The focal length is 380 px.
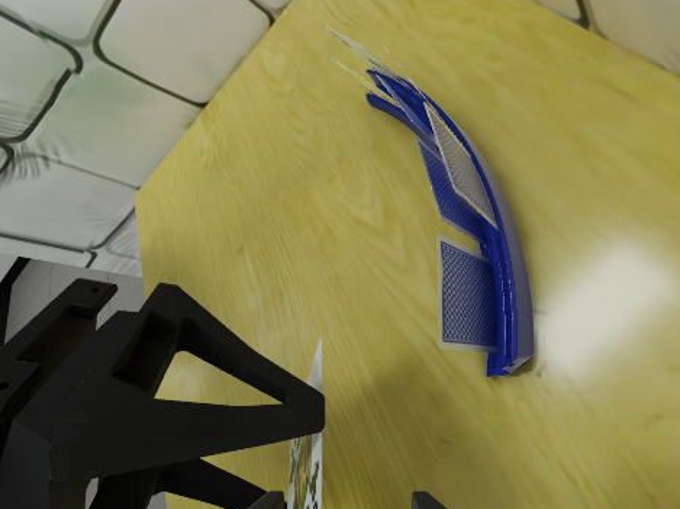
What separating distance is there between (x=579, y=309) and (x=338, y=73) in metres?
0.353

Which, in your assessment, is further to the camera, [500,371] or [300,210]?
[300,210]

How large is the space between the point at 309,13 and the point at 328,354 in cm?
45.3

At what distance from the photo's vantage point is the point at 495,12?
322 millimetres

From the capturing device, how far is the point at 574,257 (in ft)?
0.834

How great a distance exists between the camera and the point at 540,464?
25.0 centimetres

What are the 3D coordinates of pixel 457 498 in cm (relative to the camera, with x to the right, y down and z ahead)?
(7.8, 15.5, 27.7)

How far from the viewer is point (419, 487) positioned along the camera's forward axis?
0.963 ft

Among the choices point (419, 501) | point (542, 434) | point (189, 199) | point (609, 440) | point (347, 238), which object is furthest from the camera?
point (189, 199)

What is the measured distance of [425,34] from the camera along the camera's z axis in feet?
1.205

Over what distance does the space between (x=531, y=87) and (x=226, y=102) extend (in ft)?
1.507

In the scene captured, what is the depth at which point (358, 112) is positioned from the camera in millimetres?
403

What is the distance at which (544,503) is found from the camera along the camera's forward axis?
0.246m

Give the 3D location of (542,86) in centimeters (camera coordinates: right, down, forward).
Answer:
(16.1, -13.7, 28.5)

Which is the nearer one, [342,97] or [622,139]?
[622,139]

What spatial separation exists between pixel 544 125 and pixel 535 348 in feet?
0.536

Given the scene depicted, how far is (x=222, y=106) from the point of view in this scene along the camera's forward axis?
591mm

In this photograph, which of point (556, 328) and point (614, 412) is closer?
point (614, 412)

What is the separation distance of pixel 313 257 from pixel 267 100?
259 millimetres

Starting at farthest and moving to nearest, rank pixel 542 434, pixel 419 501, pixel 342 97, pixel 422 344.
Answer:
1. pixel 342 97
2. pixel 422 344
3. pixel 542 434
4. pixel 419 501

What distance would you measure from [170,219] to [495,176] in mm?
496

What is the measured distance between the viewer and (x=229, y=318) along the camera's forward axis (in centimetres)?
46.3

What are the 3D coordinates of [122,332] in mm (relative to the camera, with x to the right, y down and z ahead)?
(-70, 23, 131)
